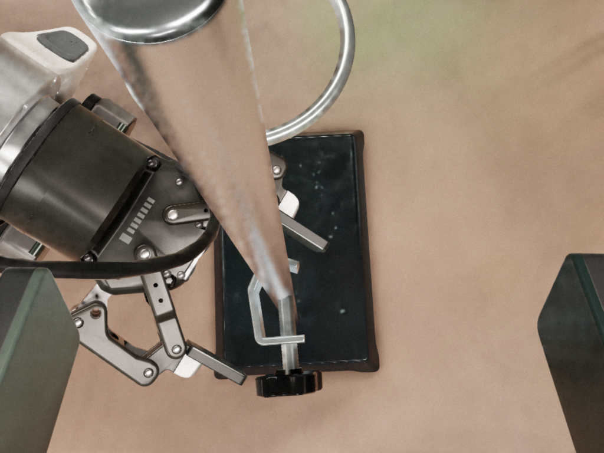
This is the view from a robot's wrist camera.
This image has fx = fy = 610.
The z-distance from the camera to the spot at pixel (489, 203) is 53.3 centimeters.
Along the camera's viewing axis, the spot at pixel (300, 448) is 49.6 centimeters out.
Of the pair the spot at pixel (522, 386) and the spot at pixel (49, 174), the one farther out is the spot at pixel (522, 386).
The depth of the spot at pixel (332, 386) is 50.5 centimeters.
